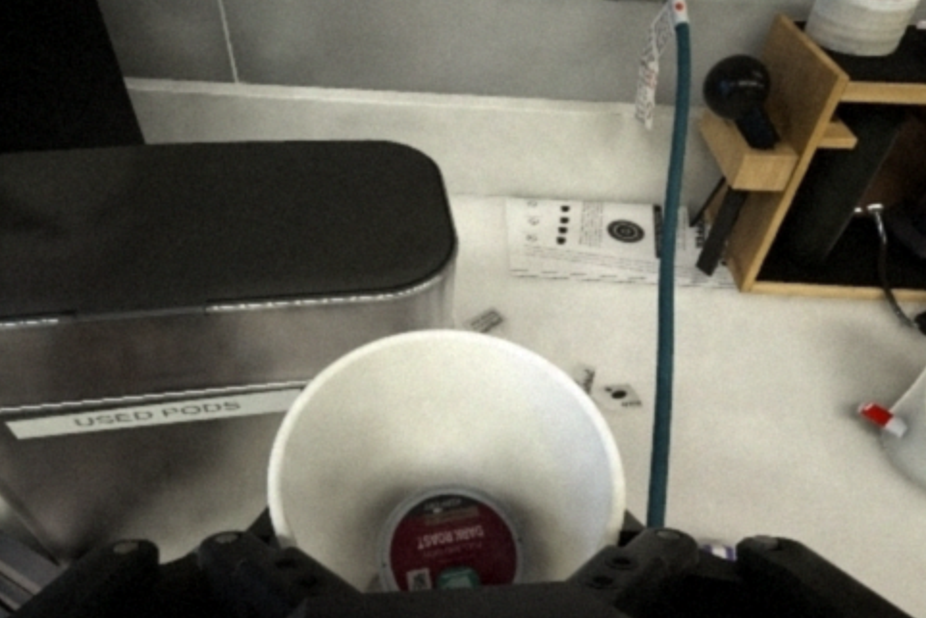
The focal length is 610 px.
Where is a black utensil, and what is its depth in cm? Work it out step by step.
Location: (730, 77)
Edge pixels: (731, 54), (745, 140)
Apparent span = sqrt((745 - 731)^2 + (140 - 54)^2) = 87 px
Physical span: about 6.7 cm
Distance = focal length * physical span / apparent span = 610 * 6.7 / 87 = 47.0 cm
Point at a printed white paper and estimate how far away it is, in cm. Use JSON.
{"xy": [574, 233], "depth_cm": 59.8}
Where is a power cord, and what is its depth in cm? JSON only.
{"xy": [661, 434], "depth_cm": 30.6}
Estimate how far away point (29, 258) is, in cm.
24.2
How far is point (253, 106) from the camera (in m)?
0.604
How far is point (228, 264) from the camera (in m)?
0.241
